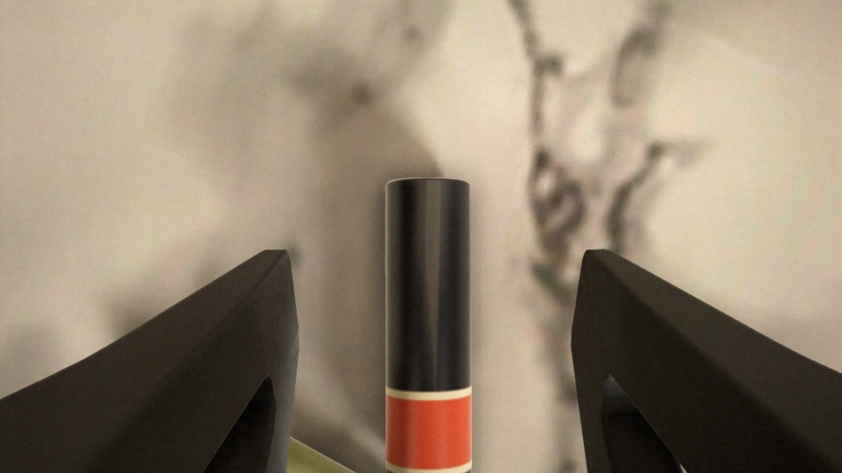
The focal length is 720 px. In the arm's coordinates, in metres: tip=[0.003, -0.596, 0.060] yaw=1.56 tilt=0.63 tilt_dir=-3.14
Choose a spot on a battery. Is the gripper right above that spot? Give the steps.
Battery: pixel (426, 231)
Where the gripper would land: (433, 288)
Gap right in the image ≈ -0.001 m
Gap up in the image ≈ 0.008 m
Image right, in the arm's axes = (cos(yaw), sin(yaw)) = (cos(1.56), sin(1.56)) = (0.011, 1.000)
Image up, in the arm's axes = (-sin(yaw), cos(yaw)) = (-1.000, 0.011)
Move = gap right · image right + gap up · image up = -0.001 · (0.011, 1.000) + 0.008 · (-1.000, 0.011) = (-0.008, -0.001) m
Target = tip + move = (0.003, -0.596) + (-0.008, -0.001) = (-0.005, -0.597) m
Distance to move = √((-0.008)² + (-0.001)²) = 0.008 m
Lined up (within 0.02 m)? 0.008 < 0.02, so yes
